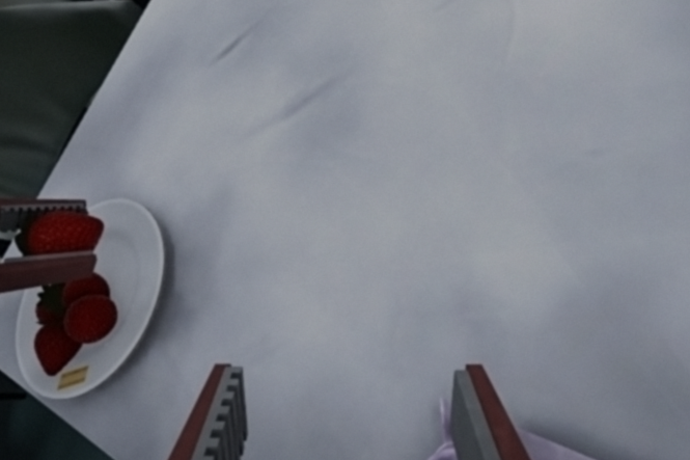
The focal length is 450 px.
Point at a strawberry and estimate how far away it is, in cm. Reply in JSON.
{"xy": [85, 322], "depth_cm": 32.2}
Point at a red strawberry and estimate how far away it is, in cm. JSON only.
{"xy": [83, 227], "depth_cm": 25.6}
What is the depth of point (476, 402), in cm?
9.7
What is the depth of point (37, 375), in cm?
34.7
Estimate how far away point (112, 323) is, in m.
0.335
